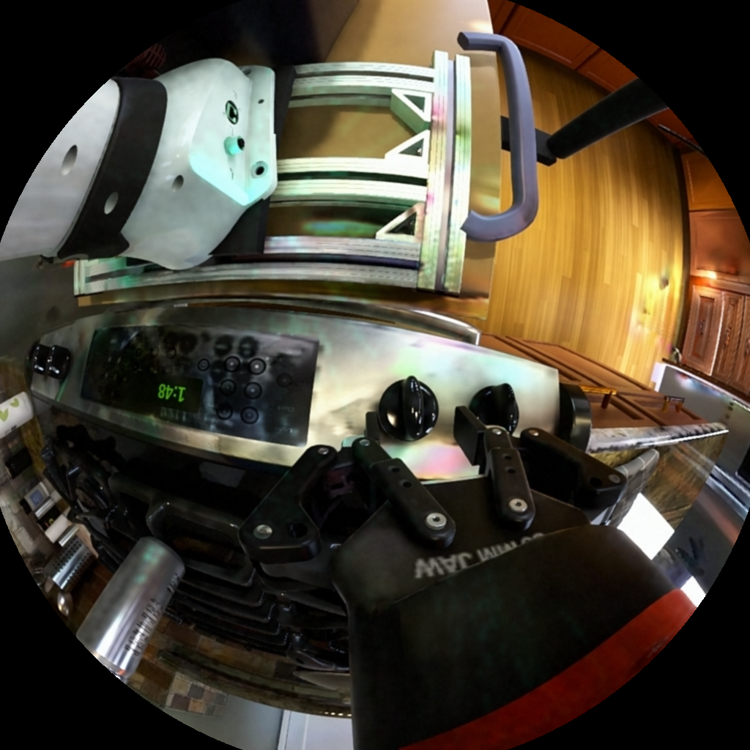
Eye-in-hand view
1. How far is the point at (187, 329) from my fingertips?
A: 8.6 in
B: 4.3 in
A
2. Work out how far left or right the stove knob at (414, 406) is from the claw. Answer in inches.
right by 0.1 in
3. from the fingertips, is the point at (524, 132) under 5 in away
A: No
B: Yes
A
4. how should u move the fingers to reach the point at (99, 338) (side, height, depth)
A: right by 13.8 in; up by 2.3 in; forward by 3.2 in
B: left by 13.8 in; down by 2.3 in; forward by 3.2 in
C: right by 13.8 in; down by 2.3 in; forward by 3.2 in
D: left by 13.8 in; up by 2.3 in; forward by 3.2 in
D
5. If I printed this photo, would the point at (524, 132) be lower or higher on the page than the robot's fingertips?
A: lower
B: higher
B
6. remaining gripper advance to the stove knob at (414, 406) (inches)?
0.4 in
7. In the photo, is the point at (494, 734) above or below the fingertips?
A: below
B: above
A
